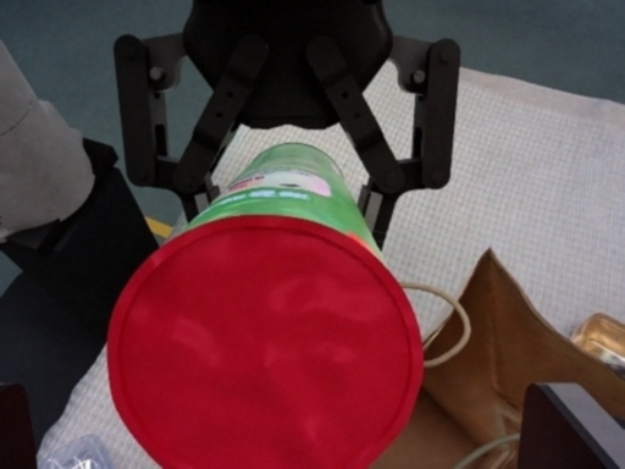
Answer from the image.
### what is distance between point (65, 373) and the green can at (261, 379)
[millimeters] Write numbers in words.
one thousand one hundred eighty-two millimetres

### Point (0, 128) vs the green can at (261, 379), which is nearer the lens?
the green can at (261, 379)

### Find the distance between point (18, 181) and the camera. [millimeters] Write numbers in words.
five hundred sixty-eight millimetres

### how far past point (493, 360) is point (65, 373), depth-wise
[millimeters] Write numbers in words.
seven hundred forty-five millimetres

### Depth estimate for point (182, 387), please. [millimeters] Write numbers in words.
one hundred six millimetres

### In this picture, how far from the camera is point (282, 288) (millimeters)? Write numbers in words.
one hundred one millimetres

